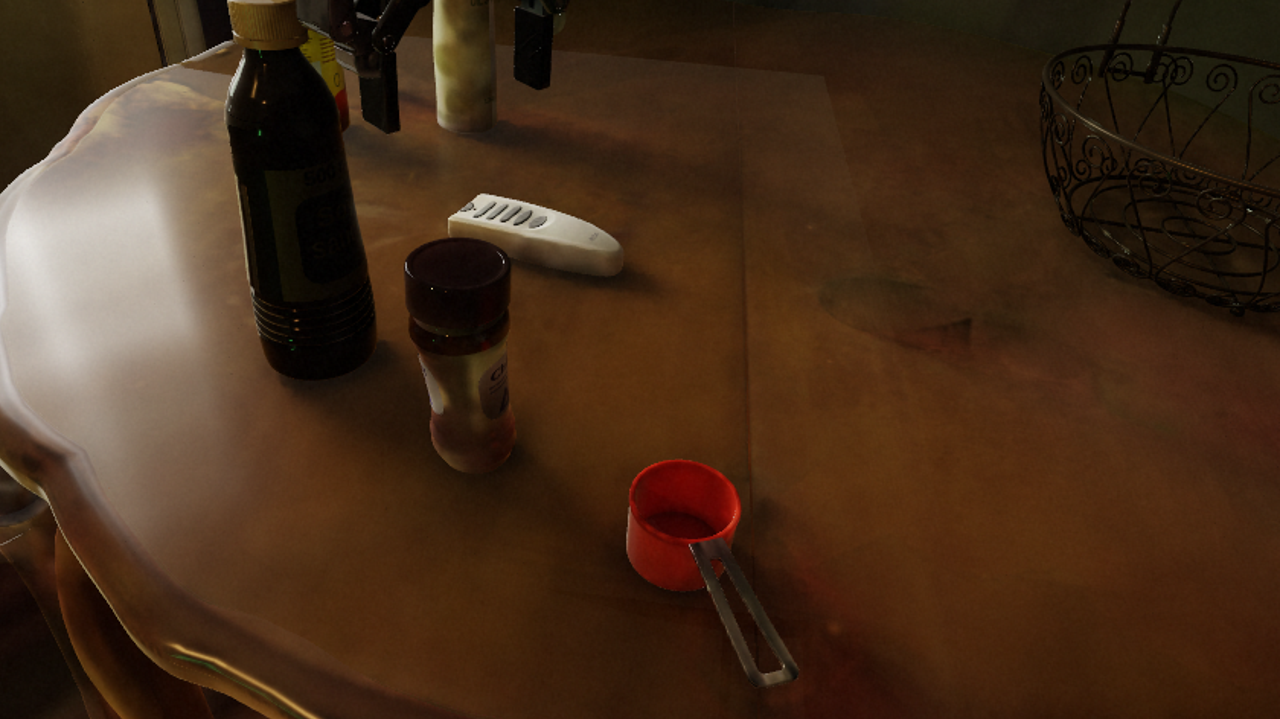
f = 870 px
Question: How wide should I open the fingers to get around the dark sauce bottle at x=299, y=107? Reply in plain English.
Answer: About 59 mm, judging by the image.

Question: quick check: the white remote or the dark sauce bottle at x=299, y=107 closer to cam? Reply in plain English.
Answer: The dark sauce bottle is the nearer one.

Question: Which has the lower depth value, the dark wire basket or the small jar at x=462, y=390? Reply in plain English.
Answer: the small jar

